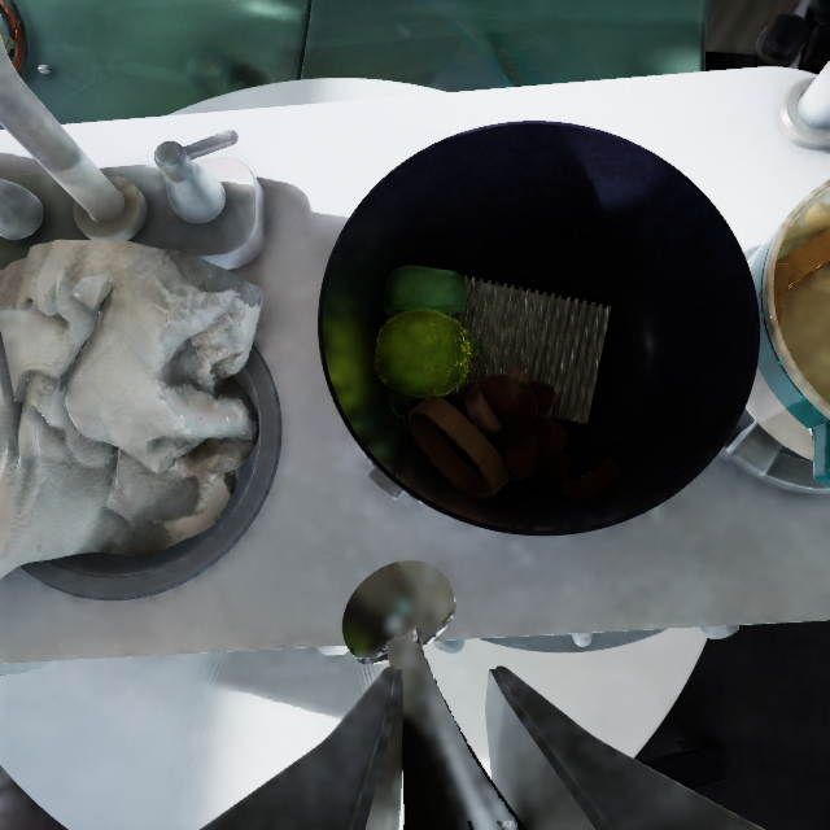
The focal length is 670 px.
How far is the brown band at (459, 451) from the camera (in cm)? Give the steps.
True size ≈ 4.9 cm
Edge pixels: (417, 405), (496, 492)
Size in pixels = √((496 - 417)² + (492 - 405)²) = 118 px
Distance from the camera = focal length · true size / size in pixels = 670 · 4.9 / 118 = 27.8 cm
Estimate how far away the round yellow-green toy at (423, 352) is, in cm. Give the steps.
True size ≈ 4.1 cm
Edge pixels: (377, 344), (470, 360)
Size in pixels = √((470 - 377)² + (360 - 344)²) = 94 px
Distance from the camera = focal length · true size / size in pixels = 670 · 4.1 / 94 = 29.2 cm
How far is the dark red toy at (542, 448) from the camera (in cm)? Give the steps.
True size ≈ 6.5 cm
Edge pixels: (484, 377), (584, 499)
Size in pixels = √((584 - 484)² + (499 - 377)²) = 158 px
Distance from the camera = focal length · true size / size in pixels = 670 · 6.5 / 158 = 27.6 cm
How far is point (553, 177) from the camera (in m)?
0.303
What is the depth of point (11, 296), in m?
0.327
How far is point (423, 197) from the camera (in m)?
0.300
